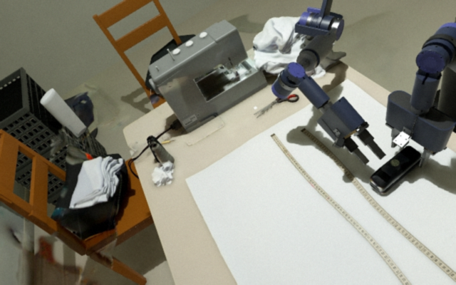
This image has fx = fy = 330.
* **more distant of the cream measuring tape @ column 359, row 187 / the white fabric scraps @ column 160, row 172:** the white fabric scraps
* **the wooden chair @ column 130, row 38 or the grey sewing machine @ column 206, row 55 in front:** the grey sewing machine
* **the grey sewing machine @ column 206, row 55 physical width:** 34.5 centimeters
